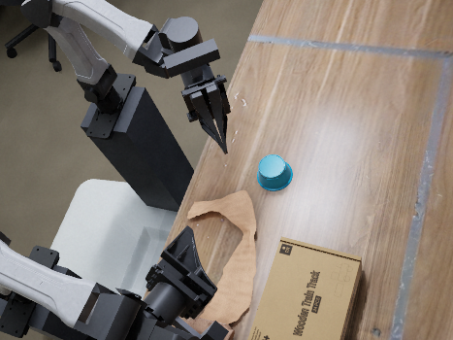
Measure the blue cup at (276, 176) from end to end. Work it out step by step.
Actual size ≈ 7.6 cm
Edges: (260, 160), (286, 186)
Apparent size = √((286 - 260)² + (186 - 160)²) = 37 px
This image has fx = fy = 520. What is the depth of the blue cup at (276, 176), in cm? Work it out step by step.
Distance from the camera = focal length × actual size / apparent size = 520 × 7.6 / 37 = 106.8 cm
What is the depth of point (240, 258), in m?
1.042
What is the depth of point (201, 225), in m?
1.112
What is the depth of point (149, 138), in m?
1.425
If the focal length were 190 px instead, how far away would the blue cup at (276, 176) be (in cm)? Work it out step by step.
Distance from the camera = focal length × actual size / apparent size = 190 × 7.6 / 37 = 39.0 cm
